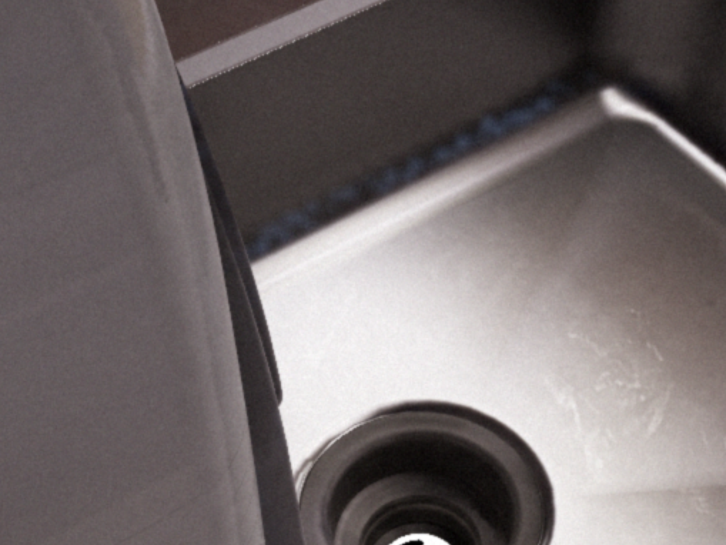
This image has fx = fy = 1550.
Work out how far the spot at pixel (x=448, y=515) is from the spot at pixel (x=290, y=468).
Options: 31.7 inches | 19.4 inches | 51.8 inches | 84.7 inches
19.4 inches
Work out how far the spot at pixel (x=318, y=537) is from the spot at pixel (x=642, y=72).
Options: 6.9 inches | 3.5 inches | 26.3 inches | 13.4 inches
13.4 inches
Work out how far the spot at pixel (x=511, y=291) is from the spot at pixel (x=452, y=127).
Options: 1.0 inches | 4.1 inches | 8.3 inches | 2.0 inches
4.1 inches
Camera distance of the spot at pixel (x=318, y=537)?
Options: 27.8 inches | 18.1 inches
27.8 inches
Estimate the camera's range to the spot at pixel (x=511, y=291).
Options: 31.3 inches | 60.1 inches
31.3 inches
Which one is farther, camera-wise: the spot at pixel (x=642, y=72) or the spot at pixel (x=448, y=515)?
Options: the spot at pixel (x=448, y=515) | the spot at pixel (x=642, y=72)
the spot at pixel (x=642, y=72)
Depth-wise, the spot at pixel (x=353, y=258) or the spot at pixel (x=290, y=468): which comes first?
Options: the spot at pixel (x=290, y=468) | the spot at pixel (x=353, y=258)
the spot at pixel (x=290, y=468)
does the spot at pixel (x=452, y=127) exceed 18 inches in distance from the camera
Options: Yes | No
Yes
